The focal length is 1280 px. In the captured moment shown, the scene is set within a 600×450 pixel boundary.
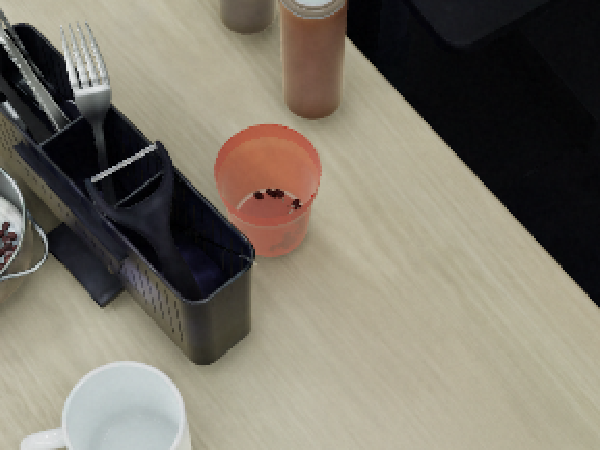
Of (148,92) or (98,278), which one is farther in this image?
(148,92)

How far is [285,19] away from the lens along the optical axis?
901 millimetres

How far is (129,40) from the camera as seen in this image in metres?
1.038

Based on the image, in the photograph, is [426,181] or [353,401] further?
[426,181]

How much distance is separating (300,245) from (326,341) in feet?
0.259

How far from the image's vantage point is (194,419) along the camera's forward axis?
2.934 ft

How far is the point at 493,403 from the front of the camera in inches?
35.43

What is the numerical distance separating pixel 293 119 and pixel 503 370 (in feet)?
0.840

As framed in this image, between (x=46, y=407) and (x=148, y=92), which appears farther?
(x=148, y=92)

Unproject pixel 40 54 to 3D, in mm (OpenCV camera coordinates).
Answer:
(-190, -124, 935)

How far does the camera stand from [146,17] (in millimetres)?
1048

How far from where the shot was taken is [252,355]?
91.6cm

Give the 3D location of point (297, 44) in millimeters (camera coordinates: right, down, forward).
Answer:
(-2, -128, 915)

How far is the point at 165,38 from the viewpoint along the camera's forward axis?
1.039m

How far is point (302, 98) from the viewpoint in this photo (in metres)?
0.976

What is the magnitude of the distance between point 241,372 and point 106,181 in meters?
0.166

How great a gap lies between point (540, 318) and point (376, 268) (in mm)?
124
